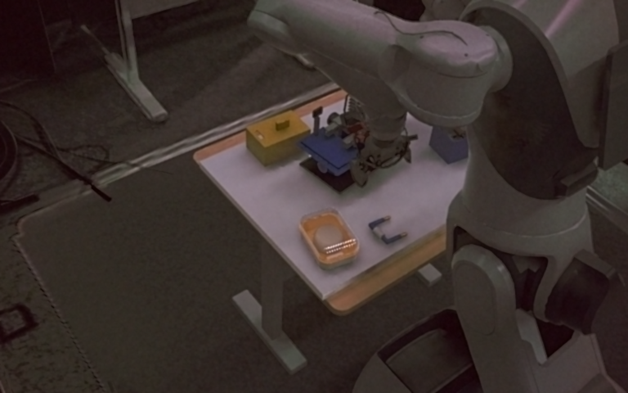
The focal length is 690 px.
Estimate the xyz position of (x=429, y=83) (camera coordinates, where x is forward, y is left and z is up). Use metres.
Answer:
(0.922, -0.155, 0.151)

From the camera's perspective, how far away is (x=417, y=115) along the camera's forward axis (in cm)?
96.1

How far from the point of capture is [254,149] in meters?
1.695

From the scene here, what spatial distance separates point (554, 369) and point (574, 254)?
27.4 centimetres

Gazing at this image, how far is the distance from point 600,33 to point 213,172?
981 millimetres

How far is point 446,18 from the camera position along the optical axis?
162.0 cm

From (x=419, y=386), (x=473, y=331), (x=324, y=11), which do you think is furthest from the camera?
(x=419, y=386)

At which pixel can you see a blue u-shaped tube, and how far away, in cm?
[389,241], 151.8 cm

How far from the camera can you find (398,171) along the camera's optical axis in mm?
1702

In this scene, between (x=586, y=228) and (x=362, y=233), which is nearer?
(x=586, y=228)

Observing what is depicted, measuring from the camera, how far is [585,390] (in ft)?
4.552

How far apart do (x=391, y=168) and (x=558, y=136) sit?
706mm

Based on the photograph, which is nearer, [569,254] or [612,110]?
[612,110]

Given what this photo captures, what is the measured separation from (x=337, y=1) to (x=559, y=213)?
52.6cm

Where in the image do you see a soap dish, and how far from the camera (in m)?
(325, 264), 1.449 m

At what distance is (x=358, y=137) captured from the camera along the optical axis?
1568 mm

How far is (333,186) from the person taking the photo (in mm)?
1640

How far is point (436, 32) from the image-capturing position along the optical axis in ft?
3.028

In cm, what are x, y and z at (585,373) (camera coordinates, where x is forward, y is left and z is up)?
(139.9, -55.4, -36.1)
